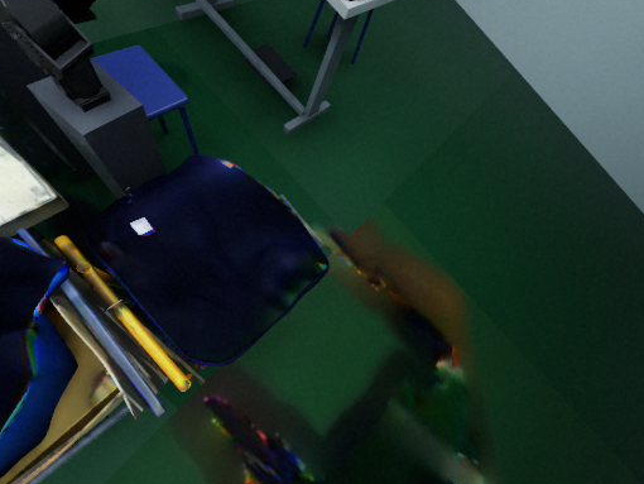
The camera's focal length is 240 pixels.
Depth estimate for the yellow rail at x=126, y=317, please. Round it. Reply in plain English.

Estimated at 43 centimetres.

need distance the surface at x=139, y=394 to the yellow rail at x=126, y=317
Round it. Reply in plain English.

Around 15 centimetres.

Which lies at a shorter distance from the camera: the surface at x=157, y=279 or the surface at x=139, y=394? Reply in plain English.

The surface at x=139, y=394 is the nearer one.

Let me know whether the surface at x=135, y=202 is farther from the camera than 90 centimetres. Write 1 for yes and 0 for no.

0

